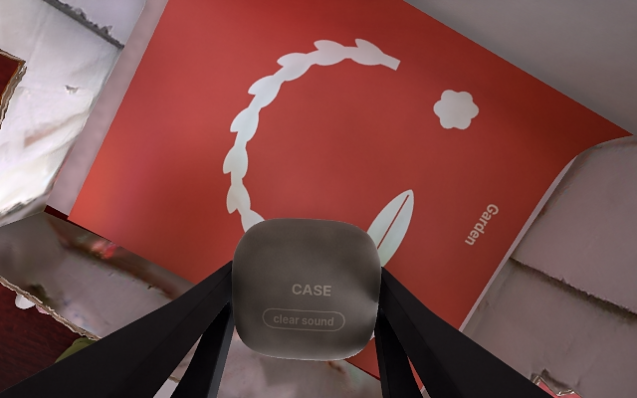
the spot at x=57, y=301 depth value (centimetres): 15
Euclidean the spot at x=413, y=387–the small rounded case @ x=305, y=272 (centimetres): 5
the small rounded case @ x=305, y=272 camera depth (centimetres): 9
the spot at x=591, y=319 distance to camera (centimetres): 14
